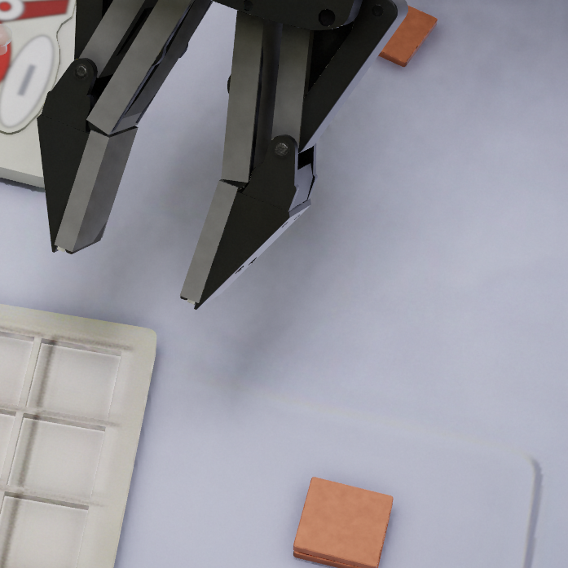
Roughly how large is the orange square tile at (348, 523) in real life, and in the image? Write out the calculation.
Physical size ≈ 2.6 cm
Edges: (301, 512), (384, 533)
Size in the image = √((384 - 301)² + (533 - 512)²) = 86 px
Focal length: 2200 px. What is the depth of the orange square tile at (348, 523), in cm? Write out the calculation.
Distance from the camera = focal length × physical size / size in the image = 2200 × 2.6 / 86 = 66.5 cm
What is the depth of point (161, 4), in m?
0.622
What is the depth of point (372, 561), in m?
0.657
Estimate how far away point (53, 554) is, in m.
0.656
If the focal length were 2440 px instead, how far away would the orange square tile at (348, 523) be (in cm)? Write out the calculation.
Distance from the camera = focal length × physical size / size in the image = 2440 × 2.6 / 86 = 73.8 cm
